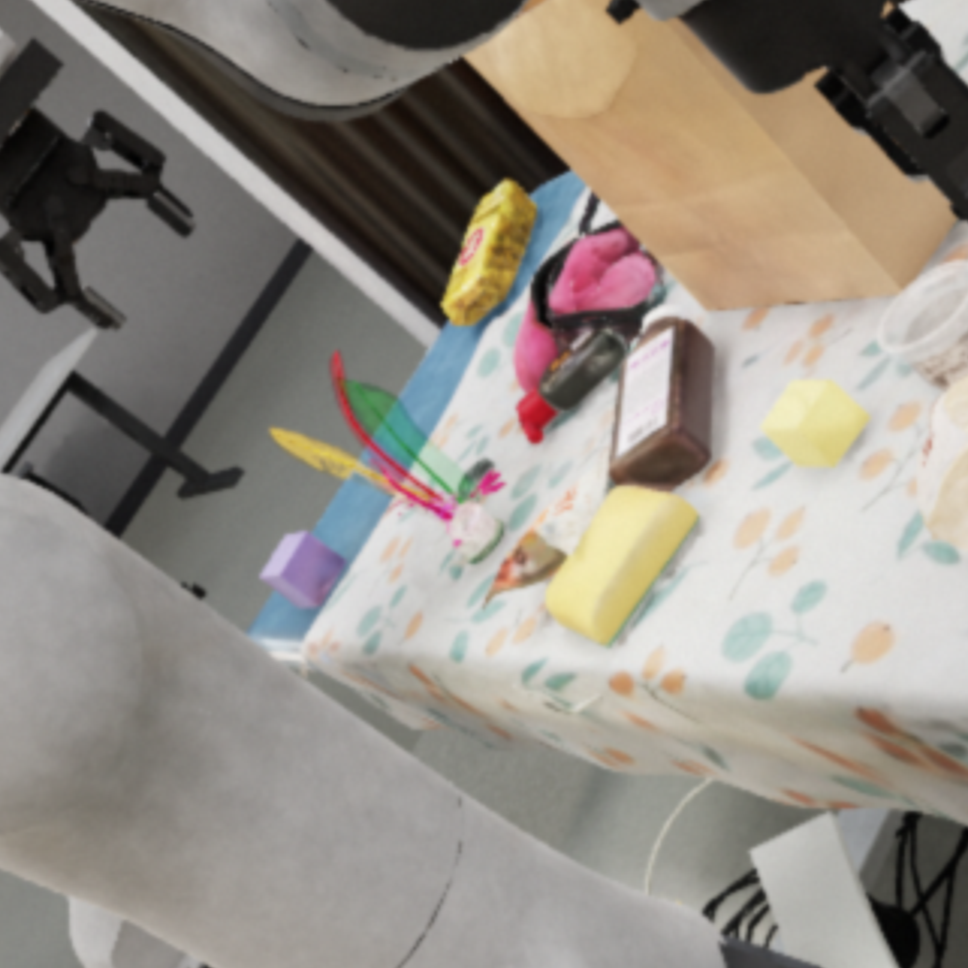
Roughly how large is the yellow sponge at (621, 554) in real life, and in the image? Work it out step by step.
Actual size ≈ 10.0 cm
Endpoints: (571, 630), (663, 492)
Size in the image = √((663 − 571)² + (630 − 492)²) = 166 px
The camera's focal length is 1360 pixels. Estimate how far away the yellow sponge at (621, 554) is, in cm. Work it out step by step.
Depth = focal length × actual size ÷ size in the image = 1360 × 10.0 ÷ 166 = 81.9 cm
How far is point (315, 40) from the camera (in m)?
0.457
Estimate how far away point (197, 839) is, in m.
0.445
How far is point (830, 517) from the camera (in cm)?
71.8
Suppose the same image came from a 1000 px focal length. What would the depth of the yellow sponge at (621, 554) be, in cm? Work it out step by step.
Depth = focal length × actual size ÷ size in the image = 1000 × 10.0 ÷ 166 = 60.2 cm
